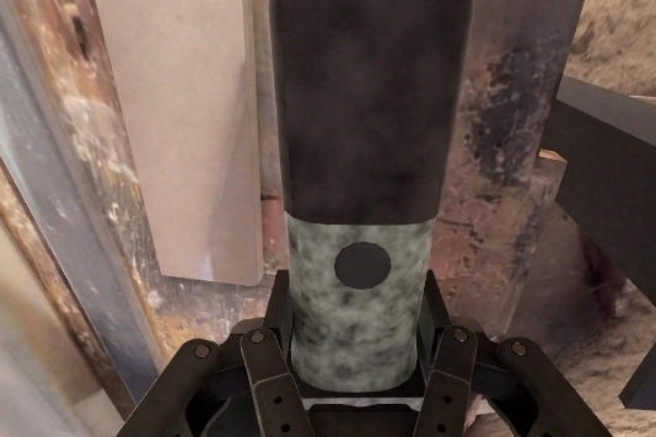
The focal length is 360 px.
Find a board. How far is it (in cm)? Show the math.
Pixel: (200, 214)
Endpoints: (130, 145), (257, 140)
Size in pixels = √((257 - 130)² + (145 - 140)²) = 127 px
True size ≈ 7.2 cm
Distance = focal length · true size / size in pixels = 360 · 7.2 / 127 = 20.4 cm
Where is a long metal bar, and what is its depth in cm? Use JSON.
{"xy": [4, 65], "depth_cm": 19.6}
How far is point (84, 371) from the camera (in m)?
0.340
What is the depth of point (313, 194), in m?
0.110
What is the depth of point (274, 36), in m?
0.095
